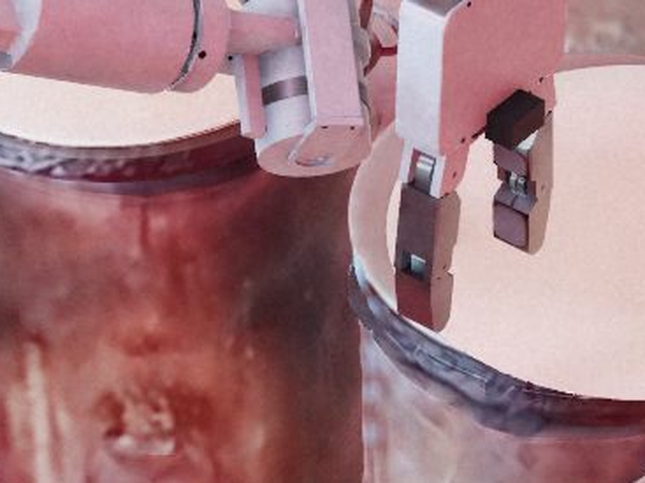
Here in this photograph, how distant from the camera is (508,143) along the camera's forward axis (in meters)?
3.848

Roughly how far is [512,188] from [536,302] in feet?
0.475

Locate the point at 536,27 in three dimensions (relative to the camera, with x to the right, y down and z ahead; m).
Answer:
(0.153, -0.153, 3.857)

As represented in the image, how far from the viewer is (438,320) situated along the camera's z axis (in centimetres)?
392.3

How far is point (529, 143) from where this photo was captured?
393.0cm

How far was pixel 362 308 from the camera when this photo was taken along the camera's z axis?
417.4cm

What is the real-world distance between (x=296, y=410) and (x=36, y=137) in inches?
14.64

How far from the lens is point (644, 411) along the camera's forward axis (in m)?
4.056

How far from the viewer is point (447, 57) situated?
376.5 centimetres

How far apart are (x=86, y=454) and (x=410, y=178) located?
713 millimetres

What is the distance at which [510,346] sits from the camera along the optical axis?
159.96 inches

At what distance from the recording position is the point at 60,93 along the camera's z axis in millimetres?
4302

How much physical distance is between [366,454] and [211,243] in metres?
0.210

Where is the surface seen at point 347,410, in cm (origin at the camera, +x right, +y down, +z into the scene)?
(2.1, 14.2, 453.9)

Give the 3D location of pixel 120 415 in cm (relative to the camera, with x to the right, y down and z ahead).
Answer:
(-16.6, 14.3, 444.7)

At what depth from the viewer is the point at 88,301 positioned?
14.333 ft
